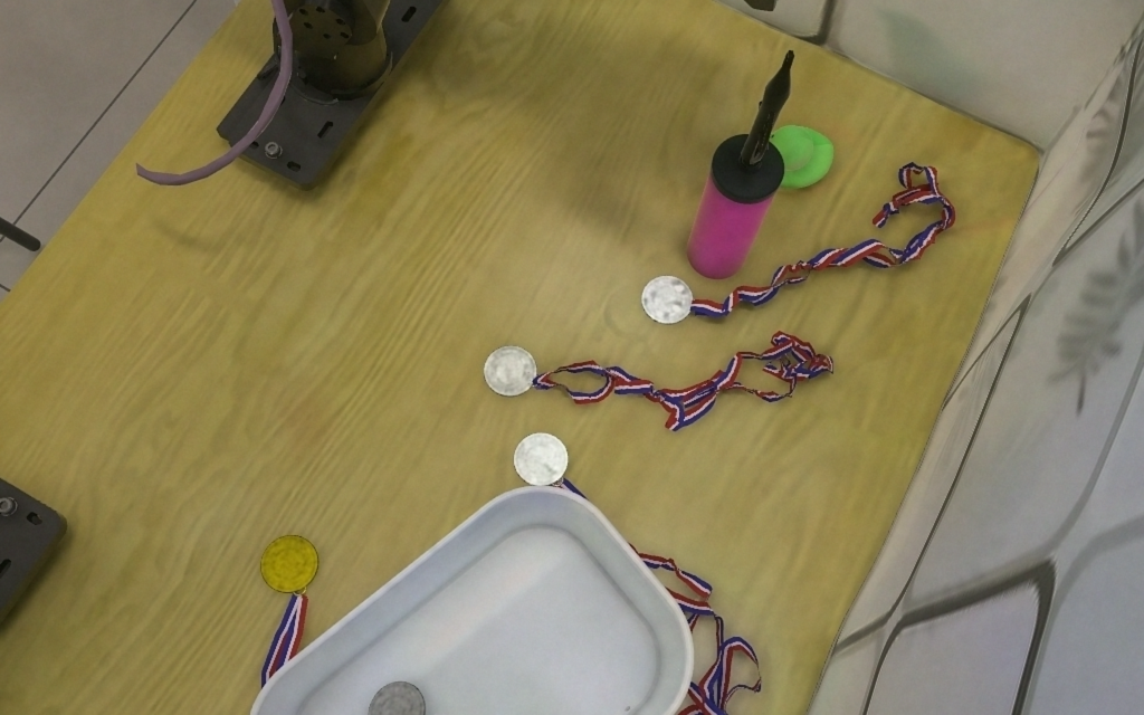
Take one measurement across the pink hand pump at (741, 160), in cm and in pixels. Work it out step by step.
Real span ≈ 4.4 cm
Edges: (716, 148), (782, 179)
Span in pixels = √((782 − 716)² + (179 − 148)²) = 73 px
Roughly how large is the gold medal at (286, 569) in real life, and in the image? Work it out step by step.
Real span ≈ 3.7 cm
Edges: (276, 590), (302, 537)
Span in pixels = √((302 − 276)² + (590 − 537)²) = 59 px
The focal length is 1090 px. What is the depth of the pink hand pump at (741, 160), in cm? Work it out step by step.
Depth = focal length × real span / span in pixels = 1090 × 4.4 / 73 = 65.7 cm
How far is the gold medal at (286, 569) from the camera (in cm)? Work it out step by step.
Depth = focal length × real span / span in pixels = 1090 × 3.7 / 59 = 68.4 cm
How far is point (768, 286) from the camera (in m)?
0.75
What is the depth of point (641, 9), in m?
0.84
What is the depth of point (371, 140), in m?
0.80
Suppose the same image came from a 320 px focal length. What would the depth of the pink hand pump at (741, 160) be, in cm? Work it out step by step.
Depth = focal length × real span / span in pixels = 320 × 4.4 / 73 = 19.3 cm
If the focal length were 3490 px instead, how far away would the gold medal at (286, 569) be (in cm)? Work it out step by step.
Depth = focal length × real span / span in pixels = 3490 × 3.7 / 59 = 218.9 cm
